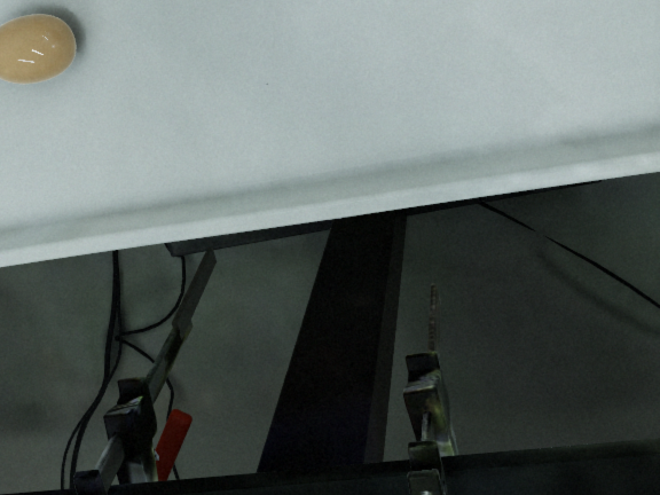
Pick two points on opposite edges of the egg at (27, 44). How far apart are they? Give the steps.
True size ≈ 4.4 cm
Endpoints: (21, 16), (37, 82)
Size in pixels = sqrt((37 - 21)^2 + (82 - 16)^2) = 68 px
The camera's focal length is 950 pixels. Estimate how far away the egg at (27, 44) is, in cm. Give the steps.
Depth = focal length * true size / size in pixels = 950 * 4.4 / 68 = 61.5 cm
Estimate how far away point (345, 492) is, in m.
0.556
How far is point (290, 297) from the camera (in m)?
1.463
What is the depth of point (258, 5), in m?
0.609
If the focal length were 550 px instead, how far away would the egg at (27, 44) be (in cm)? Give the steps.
Depth = focal length * true size / size in pixels = 550 * 4.4 / 68 = 35.6 cm
